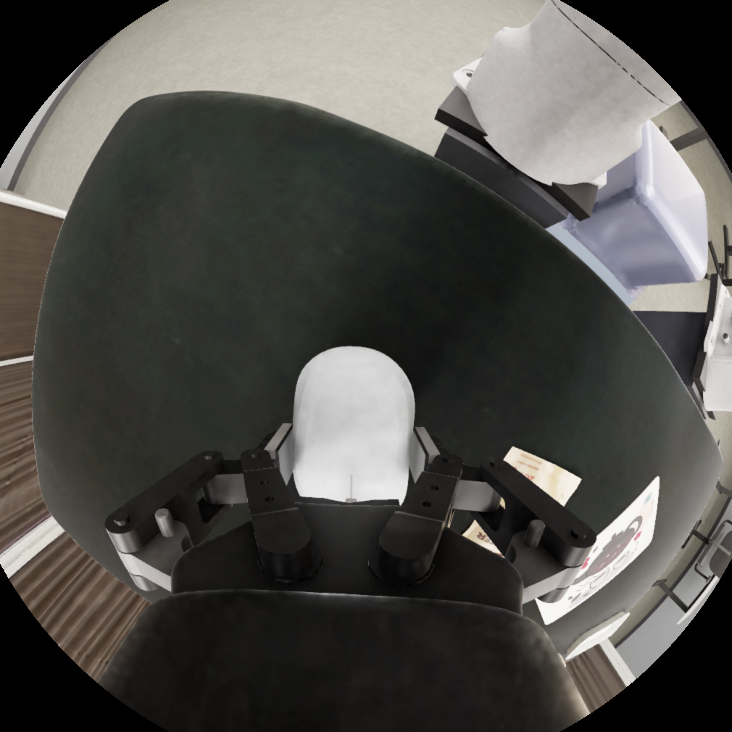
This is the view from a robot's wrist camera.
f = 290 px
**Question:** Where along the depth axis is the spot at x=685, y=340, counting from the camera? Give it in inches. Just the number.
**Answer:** 10

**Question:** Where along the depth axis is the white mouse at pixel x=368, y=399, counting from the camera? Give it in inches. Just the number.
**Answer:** 5

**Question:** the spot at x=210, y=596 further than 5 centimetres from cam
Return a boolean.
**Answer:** false

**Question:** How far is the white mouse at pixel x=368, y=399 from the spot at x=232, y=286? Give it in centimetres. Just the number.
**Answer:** 16

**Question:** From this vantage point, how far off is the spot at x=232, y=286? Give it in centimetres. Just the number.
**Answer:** 20

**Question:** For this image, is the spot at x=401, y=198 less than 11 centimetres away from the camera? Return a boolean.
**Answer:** false

